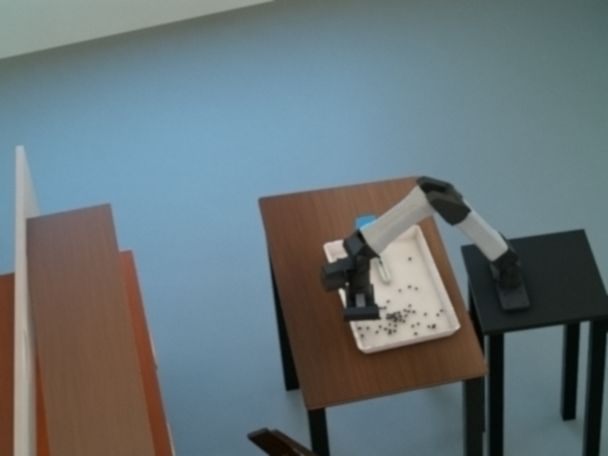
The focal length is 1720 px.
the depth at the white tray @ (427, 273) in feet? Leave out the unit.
14.8
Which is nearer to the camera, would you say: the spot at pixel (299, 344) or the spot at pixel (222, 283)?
spot at pixel (299, 344)
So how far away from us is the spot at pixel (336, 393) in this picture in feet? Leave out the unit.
13.9
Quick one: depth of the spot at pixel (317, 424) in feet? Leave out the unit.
14.1
